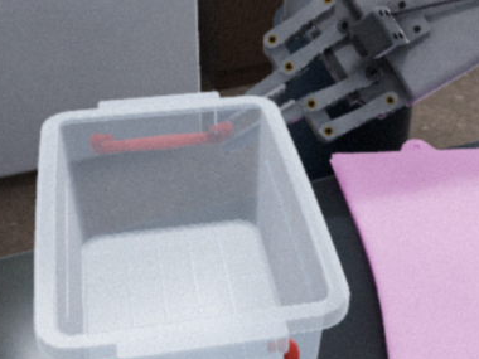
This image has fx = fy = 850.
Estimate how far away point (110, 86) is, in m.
1.928
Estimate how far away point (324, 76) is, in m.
0.838
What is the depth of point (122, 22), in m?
1.856
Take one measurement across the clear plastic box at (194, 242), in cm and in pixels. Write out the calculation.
Actual size ~ 14.2 cm
Opposite edges: (35, 242), (332, 242)
Size in the image = 332 - 35 = 297 px
